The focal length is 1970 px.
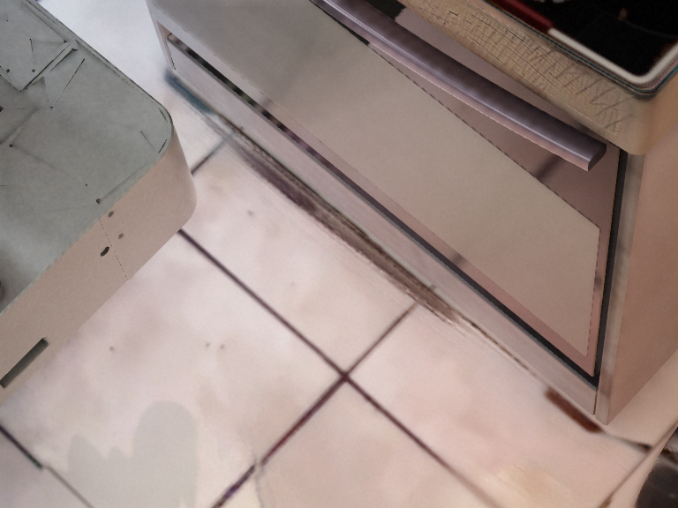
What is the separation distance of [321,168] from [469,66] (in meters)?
0.646

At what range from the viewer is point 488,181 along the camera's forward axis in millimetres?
1966

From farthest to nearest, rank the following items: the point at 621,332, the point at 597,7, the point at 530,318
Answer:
the point at 530,318 > the point at 621,332 > the point at 597,7

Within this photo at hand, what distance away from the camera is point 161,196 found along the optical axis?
2.337 meters

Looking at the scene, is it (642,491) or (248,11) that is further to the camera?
(642,491)

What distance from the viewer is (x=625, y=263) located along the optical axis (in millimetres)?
1880

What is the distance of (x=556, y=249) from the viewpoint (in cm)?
196.8

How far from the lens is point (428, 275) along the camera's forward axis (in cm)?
240.9

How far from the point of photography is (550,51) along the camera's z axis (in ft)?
5.186

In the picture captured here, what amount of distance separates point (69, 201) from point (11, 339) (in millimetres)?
173

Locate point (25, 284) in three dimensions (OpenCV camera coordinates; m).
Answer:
(-0.354, 0.034, 2.221)

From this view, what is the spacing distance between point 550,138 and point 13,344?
2.796 ft

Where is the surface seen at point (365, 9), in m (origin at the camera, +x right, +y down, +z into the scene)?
(0.024, -0.215, 1.730)

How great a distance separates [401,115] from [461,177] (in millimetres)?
89

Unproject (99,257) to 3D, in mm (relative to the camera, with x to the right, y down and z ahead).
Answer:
(-281, 4, 2311)

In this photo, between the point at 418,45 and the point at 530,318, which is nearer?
the point at 418,45

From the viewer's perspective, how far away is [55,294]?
7.487ft

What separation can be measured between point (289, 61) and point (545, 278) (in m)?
0.370

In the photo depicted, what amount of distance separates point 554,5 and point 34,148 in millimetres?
889

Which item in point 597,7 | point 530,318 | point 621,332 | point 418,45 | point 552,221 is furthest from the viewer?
point 530,318

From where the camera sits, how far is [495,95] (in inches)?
66.42

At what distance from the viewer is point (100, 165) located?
227.2cm

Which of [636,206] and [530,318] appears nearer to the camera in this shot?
[636,206]
